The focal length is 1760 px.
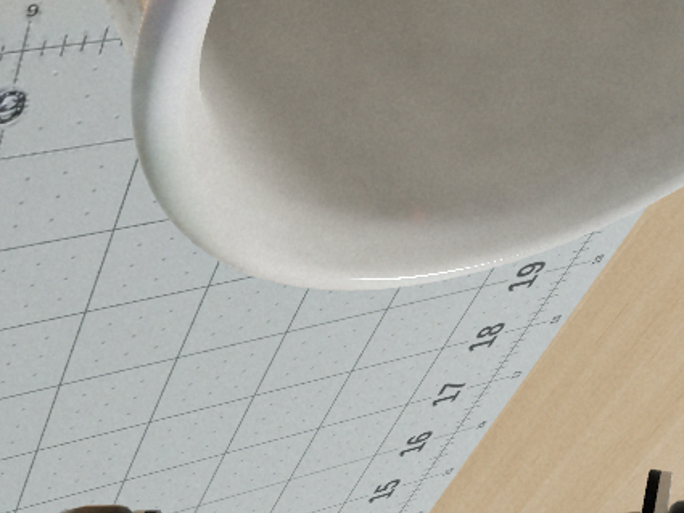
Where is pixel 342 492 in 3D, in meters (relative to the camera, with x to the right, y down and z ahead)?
(0.000, 0.063, 0.466)

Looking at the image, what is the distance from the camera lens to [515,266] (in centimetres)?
39.6

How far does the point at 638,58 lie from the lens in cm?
16.3

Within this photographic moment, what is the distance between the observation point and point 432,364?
16.59 inches

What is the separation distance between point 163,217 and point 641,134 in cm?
16.3

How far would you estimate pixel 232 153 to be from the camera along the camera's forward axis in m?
0.136

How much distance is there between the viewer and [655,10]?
0.164 metres

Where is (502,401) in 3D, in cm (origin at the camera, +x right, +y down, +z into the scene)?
(4.3, 3.8, 46.3)

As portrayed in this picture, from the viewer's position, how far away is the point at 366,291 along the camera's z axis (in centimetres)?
37.3

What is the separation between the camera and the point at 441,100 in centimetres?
16.2

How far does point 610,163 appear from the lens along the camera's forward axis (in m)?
0.161

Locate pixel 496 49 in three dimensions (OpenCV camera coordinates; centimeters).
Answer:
(1.5, -2.0, 16.6)

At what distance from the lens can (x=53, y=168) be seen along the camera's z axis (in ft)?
0.940

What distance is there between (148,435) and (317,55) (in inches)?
9.24
